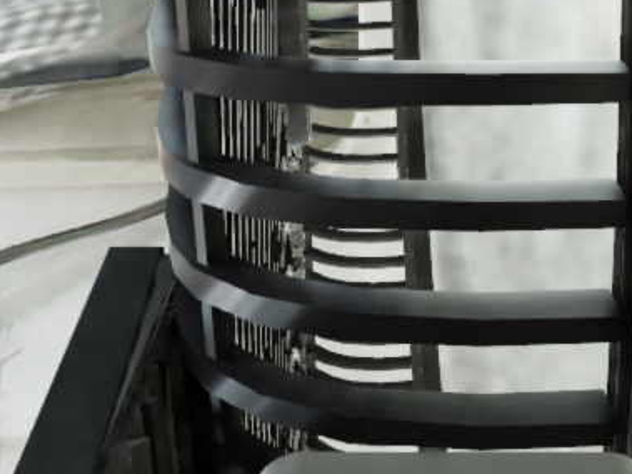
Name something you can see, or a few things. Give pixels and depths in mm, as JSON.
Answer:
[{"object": "cord", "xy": [110, 226], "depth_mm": 702}]

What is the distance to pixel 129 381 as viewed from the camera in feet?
0.474

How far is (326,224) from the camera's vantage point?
0.128 m

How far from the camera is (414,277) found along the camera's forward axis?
57.0cm

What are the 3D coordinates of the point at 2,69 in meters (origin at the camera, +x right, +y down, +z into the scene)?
(-0.170, -0.091, 0.782)

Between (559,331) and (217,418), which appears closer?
(559,331)

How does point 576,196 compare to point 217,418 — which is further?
point 217,418

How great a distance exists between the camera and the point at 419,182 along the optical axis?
5.07 inches

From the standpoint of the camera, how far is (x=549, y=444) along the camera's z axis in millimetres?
134

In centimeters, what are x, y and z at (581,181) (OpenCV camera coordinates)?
(2.4, -0.5, 12.8)

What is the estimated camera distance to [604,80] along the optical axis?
0.120 m

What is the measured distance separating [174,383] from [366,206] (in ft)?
0.139

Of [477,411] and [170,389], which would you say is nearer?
[477,411]

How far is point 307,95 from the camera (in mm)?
124

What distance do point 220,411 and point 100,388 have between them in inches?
0.51

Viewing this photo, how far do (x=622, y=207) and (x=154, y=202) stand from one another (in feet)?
1.982

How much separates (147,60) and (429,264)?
0.270m

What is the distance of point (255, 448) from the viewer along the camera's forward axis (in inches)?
5.92
